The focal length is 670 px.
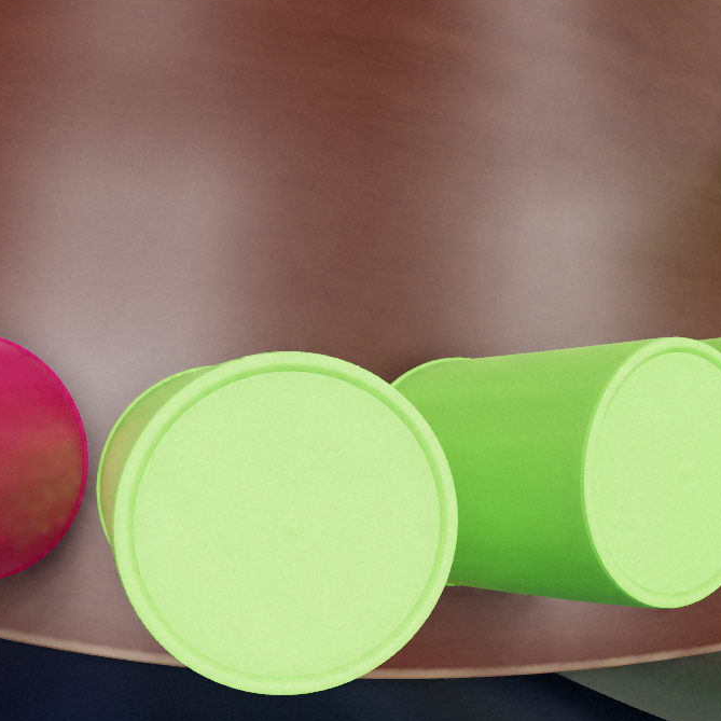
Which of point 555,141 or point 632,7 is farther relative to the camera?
point 632,7

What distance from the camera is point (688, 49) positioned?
0.231 metres

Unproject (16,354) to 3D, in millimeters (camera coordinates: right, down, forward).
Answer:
(-72, -1, 129)

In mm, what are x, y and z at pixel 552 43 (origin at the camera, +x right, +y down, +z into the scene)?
(69, -107, 208)

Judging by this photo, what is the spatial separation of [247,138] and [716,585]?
150mm

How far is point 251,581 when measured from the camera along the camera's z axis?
0.075 m

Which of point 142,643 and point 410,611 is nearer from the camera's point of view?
point 410,611

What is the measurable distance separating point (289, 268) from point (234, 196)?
0.024m

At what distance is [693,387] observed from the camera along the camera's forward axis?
9.8 centimetres

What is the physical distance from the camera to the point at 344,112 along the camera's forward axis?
7.05 inches

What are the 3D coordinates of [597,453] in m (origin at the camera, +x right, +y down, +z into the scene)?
(0.034, 0.013, 0.091)

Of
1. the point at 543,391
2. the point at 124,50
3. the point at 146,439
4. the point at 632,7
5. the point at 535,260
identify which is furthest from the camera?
the point at 632,7

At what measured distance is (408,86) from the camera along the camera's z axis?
7.36 inches

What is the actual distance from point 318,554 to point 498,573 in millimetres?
53

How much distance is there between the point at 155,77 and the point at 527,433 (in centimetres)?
13.5

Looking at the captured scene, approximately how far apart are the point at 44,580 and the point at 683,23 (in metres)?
0.300

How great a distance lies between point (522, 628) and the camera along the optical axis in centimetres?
17.4

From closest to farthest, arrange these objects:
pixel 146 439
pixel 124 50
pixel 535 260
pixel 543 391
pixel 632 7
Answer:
pixel 146 439 < pixel 543 391 < pixel 124 50 < pixel 535 260 < pixel 632 7

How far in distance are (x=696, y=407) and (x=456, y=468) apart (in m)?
0.044

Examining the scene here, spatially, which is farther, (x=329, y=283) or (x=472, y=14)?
(x=472, y=14)

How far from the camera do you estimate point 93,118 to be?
15.8cm

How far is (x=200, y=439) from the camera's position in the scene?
0.247 ft

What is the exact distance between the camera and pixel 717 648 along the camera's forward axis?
0.195 metres
